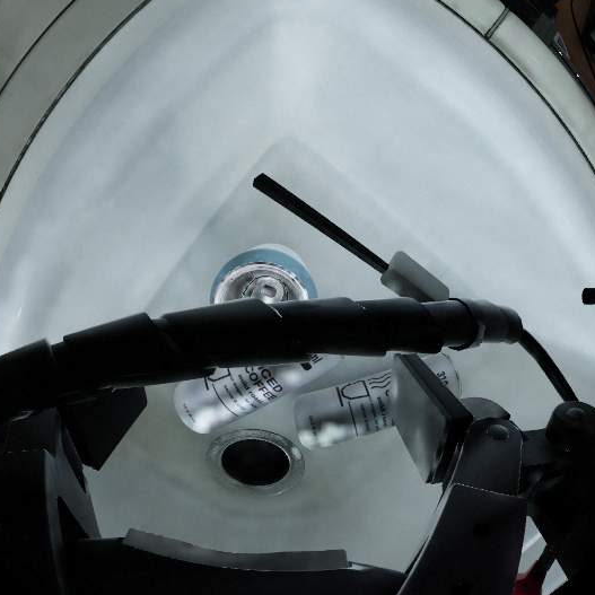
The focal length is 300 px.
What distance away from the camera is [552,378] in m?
0.061

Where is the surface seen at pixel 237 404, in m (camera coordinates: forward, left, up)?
(0.243, 0.050, -0.093)

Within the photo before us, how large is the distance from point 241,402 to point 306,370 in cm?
6.2

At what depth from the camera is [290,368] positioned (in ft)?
0.776

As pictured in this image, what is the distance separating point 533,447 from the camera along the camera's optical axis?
4.5 cm

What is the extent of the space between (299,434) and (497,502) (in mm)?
250

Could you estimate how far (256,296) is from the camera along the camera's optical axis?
0.161m

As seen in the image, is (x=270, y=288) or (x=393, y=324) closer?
(x=393, y=324)

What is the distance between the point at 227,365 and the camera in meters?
0.035

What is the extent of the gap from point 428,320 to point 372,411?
0.763 feet

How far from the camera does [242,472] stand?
352 millimetres

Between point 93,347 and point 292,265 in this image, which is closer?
point 93,347

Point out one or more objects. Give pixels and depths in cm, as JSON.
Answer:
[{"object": "silver can", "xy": [335, 416], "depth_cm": 25.3}]

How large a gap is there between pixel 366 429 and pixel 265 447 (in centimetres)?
17.0

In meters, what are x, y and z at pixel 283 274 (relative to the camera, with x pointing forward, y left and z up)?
(0.162, 0.007, 0.012)

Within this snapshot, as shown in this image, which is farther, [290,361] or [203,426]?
[203,426]

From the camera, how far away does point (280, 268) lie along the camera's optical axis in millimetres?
155

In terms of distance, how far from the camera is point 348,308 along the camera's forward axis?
4.2 centimetres
